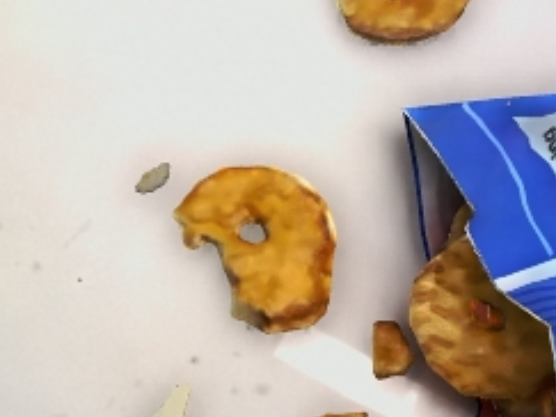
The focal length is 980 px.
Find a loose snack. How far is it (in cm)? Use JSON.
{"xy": [280, 280], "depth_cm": 23.1}
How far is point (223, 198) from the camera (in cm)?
23.9
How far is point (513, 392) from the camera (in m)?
0.21
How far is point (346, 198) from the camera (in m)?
0.24
